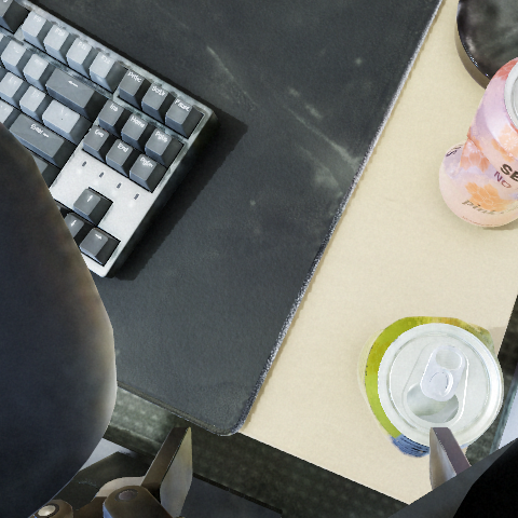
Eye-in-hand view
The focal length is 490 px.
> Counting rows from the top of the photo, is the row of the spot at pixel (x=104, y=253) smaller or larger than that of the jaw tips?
Smaller.
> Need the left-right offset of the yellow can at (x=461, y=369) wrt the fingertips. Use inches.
right 2.6
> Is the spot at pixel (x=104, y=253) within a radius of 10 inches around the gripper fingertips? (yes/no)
Yes.
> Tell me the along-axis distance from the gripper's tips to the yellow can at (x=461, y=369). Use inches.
1.2
